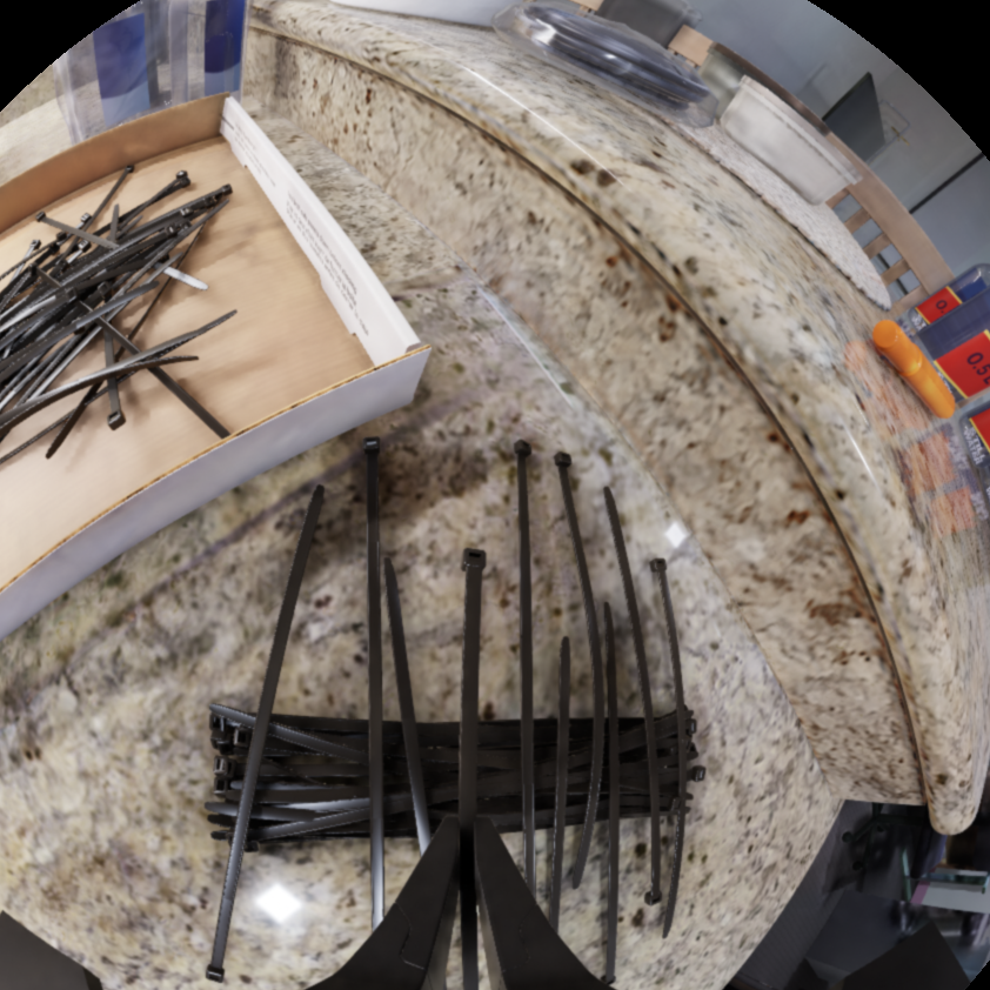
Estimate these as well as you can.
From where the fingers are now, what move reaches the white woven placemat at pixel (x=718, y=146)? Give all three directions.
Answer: right 16 cm / up 30 cm / forward 16 cm
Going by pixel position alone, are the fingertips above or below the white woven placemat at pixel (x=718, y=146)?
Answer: below
